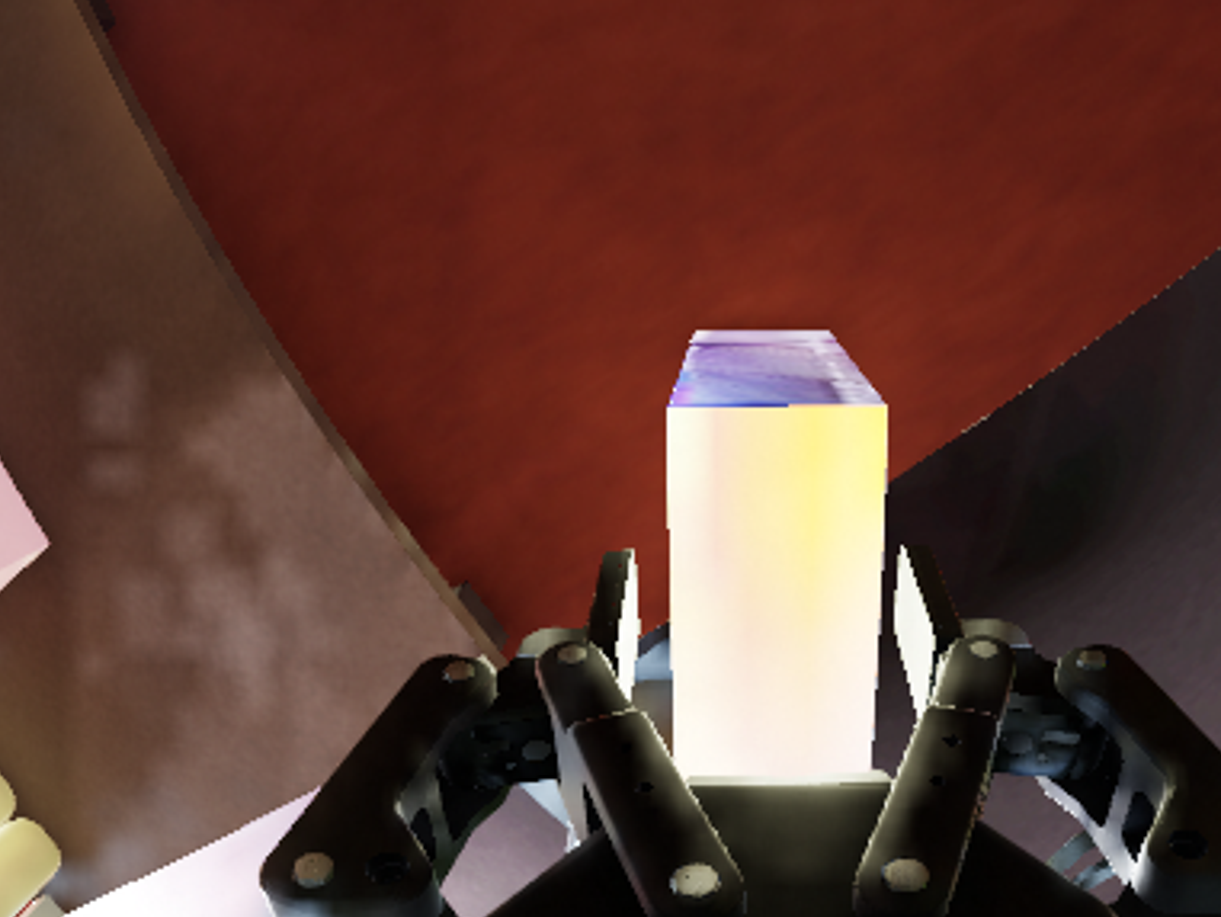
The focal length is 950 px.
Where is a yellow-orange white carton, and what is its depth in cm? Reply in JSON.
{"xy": [805, 530], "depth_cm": 18.5}
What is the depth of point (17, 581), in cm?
26.7
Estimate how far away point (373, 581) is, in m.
0.265
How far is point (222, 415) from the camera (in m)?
0.259
